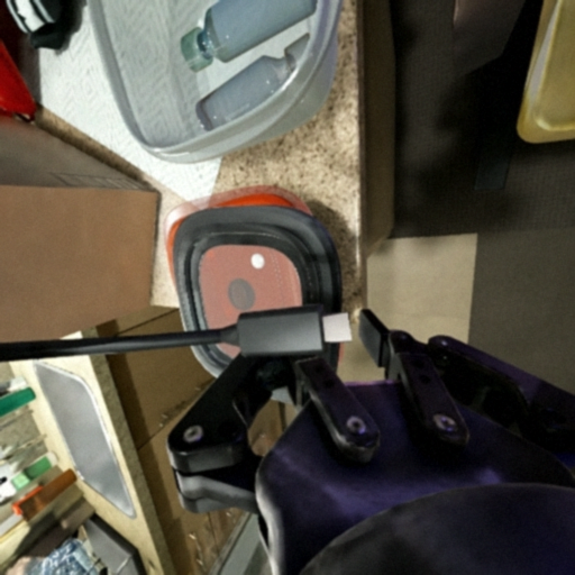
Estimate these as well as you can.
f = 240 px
> distance camera the surface at 255,370
(Unit: millimeters) Tell me briefly.
Along the camera's viewing axis, the surface at 255,370 is 105 mm out.
> Is the surface at 513,91 further back in the scene than the surface at 111,248? Yes or no?
Yes
> Is the surface at 146,373 at less than 500 mm from the camera? Yes or no?
No
> How far from the camera would you say the surface at 345,256 is (millimeters)? Tell me briefly.
Along the camera's viewing axis, the surface at 345,256 is 221 mm out.
> How much is the distance from the surface at 345,256 to the surface at 513,91 (millimeters)? Tell me briefly.
The distance separating the surface at 345,256 and the surface at 513,91 is roughly 890 mm.
> In three-dimensional space, how far apart are the surface at 111,248 and the surface at 268,471 (millimeters)? Tell me briefly.
From the surface at 111,248 to the surface at 268,471 it is 312 mm.
> what depth is the surface at 268,471 at
(Unit: millimeters) Tell me briefly.
The depth of the surface at 268,471 is 63 mm.
> Give me the range from the camera to the surface at 563,158. (Unit: millimeters) Tell me briefly.
The distance from the camera to the surface at 563,158 is 719 mm.
